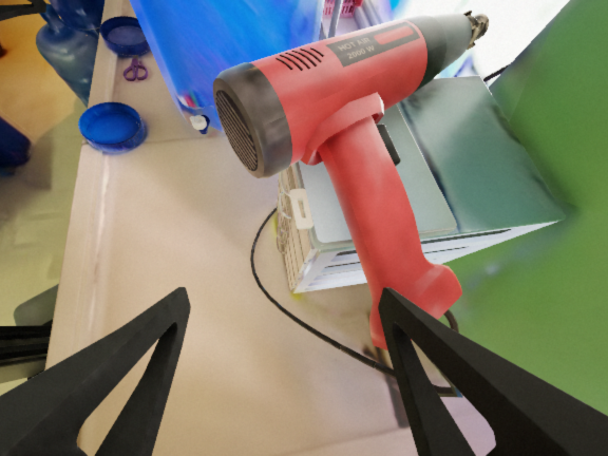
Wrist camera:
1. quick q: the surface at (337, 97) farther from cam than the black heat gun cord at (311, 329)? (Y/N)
N
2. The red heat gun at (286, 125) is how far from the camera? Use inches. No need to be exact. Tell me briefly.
6 in.
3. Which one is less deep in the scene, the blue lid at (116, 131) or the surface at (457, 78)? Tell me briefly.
Looks like the surface at (457, 78).
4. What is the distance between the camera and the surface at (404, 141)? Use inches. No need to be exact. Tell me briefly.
About 9 in from the camera.
